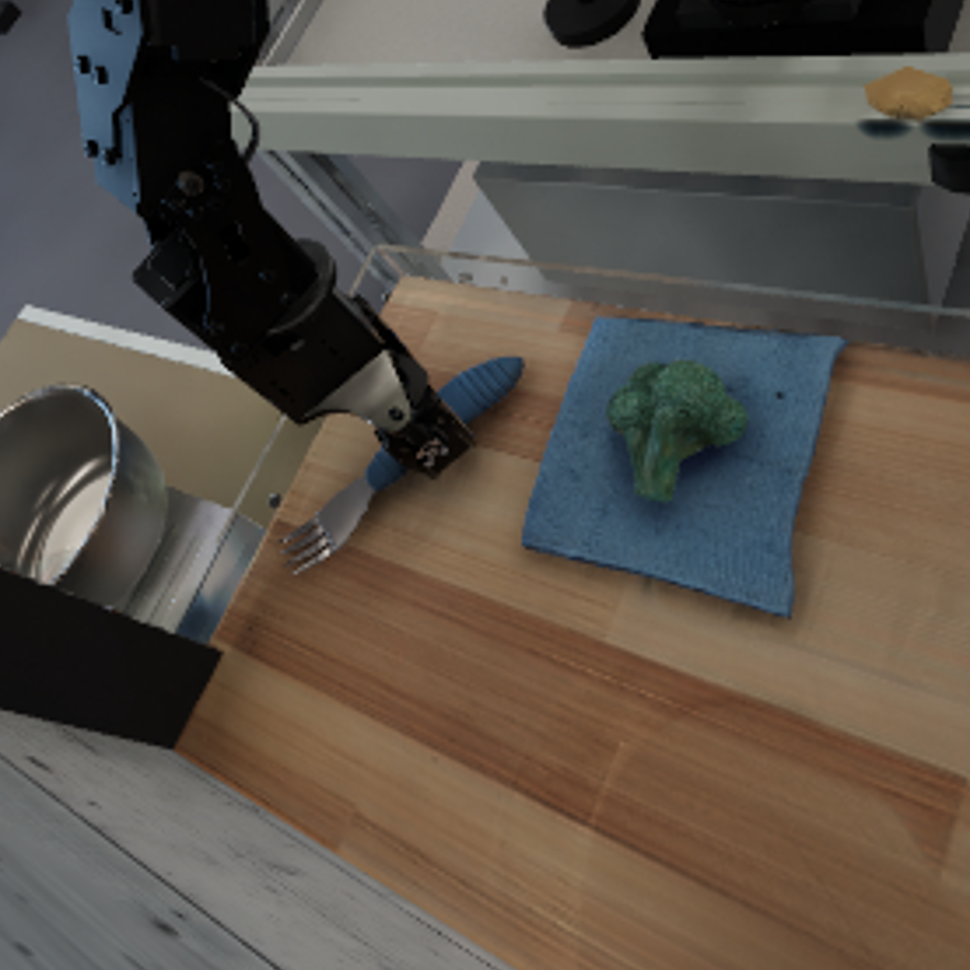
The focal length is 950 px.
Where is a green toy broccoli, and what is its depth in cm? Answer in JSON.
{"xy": [695, 421], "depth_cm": 33.8}
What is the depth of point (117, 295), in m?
1.537
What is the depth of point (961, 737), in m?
0.287
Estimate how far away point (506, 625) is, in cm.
36.9
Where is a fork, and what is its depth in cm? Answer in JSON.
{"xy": [344, 513], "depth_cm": 42.5}
